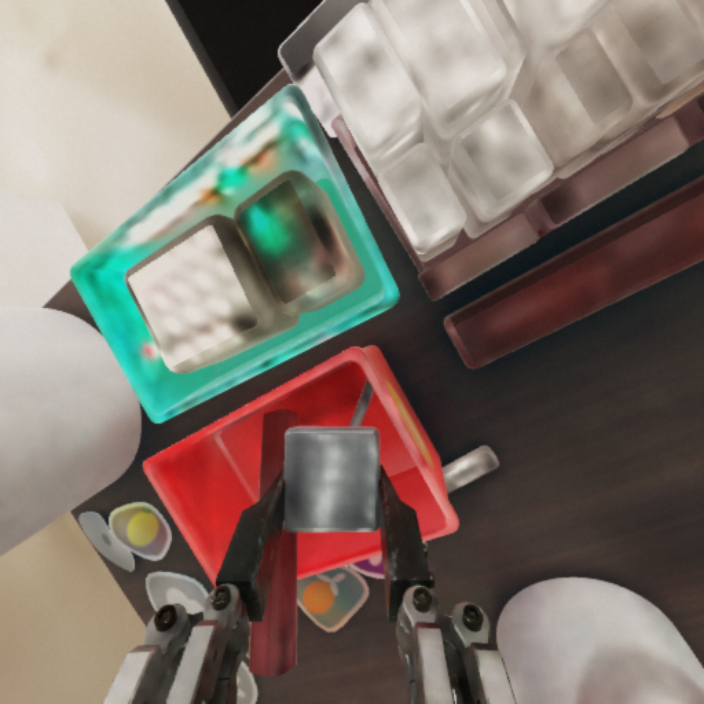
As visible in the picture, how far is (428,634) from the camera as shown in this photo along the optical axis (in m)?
0.077

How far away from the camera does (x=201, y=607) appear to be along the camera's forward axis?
0.867ft

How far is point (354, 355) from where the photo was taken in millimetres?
135

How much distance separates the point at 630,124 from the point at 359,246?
4.45 inches

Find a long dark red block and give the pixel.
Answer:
[490,322]

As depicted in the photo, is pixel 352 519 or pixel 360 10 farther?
pixel 352 519

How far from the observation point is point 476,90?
3.64 inches

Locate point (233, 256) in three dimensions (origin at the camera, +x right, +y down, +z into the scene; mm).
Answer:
(-56, -45, 150)

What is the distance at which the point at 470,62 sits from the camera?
0.091m

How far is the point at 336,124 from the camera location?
0.461ft

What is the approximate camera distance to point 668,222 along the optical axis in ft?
0.410

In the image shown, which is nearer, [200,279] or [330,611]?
[200,279]

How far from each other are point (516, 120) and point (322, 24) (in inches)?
3.27

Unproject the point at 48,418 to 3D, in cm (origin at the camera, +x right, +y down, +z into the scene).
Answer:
(-16.7, 3.7, 17.6)

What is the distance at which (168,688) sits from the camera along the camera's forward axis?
0.086m

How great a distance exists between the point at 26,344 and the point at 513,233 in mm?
259

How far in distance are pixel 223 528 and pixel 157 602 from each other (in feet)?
0.523

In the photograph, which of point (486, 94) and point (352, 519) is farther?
point (352, 519)
